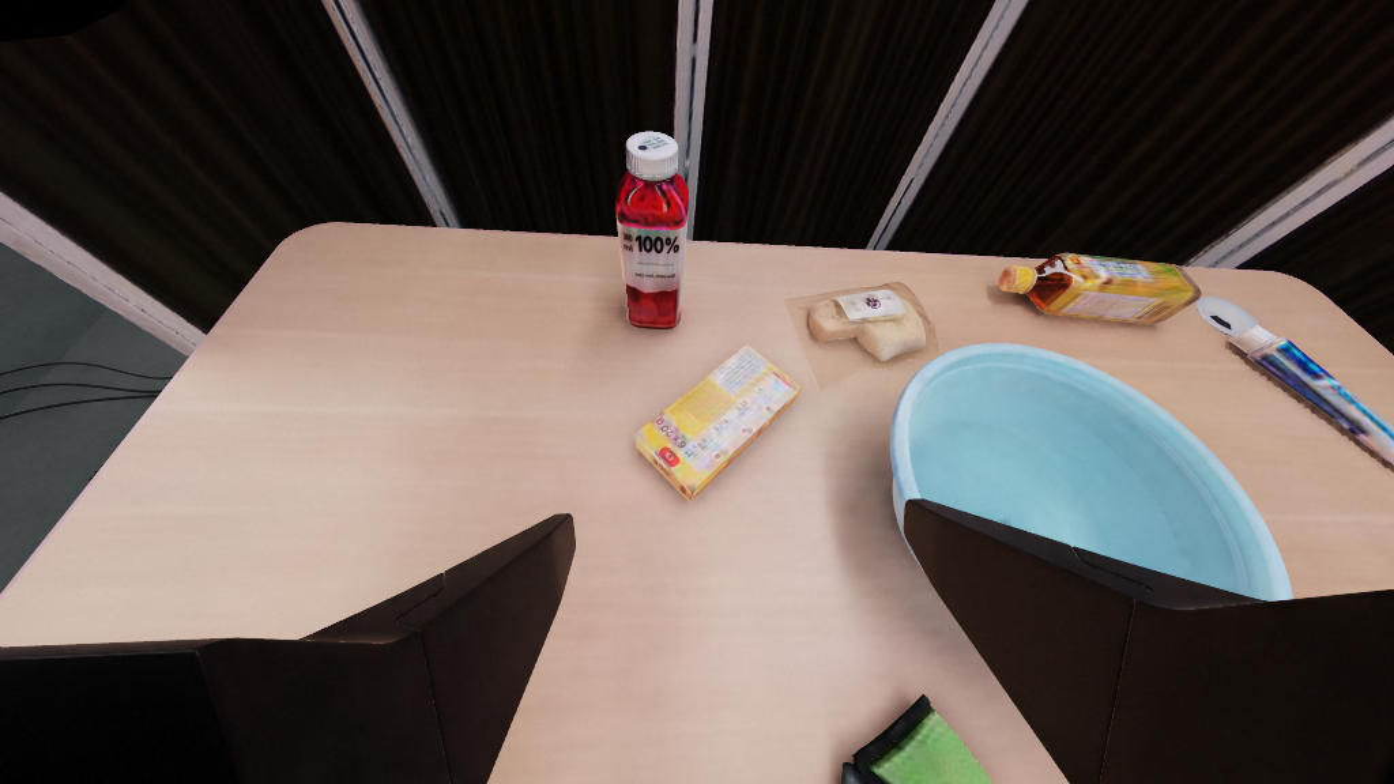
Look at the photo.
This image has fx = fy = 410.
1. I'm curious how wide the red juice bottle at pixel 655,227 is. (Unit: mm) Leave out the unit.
59
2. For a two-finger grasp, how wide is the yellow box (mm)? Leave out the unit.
74
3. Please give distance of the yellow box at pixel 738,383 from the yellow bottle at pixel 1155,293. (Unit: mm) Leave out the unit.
510
